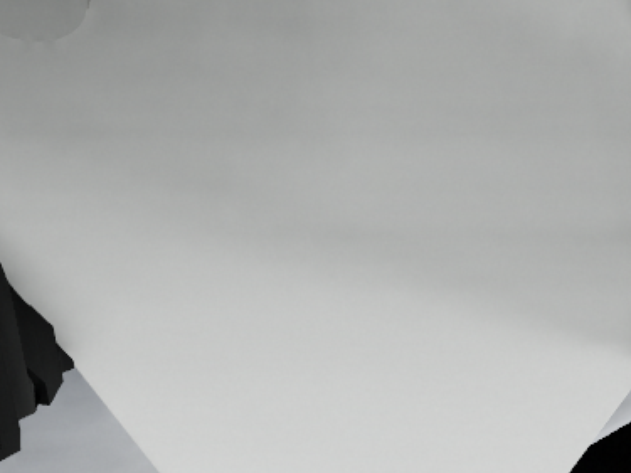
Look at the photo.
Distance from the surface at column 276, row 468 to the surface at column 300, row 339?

4.7 cm.

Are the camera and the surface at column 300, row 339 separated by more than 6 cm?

Yes.

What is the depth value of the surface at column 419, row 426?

9.8 cm.

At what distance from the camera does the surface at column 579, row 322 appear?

7.2 cm.

